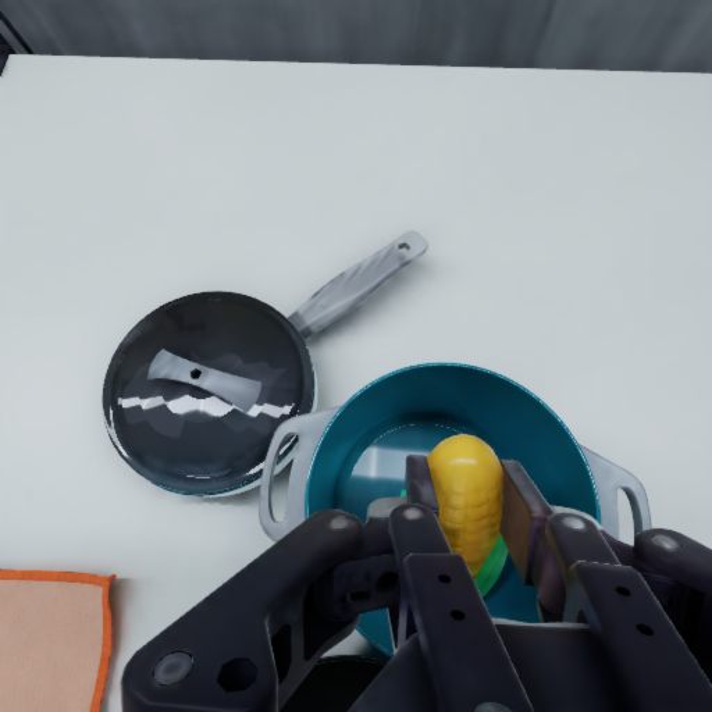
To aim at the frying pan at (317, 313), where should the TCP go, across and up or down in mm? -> 64 millimetres to the left, then 45 millimetres up
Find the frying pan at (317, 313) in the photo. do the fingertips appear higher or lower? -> lower
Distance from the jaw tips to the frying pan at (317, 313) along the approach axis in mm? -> 119 millimetres
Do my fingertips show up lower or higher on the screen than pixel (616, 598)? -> higher
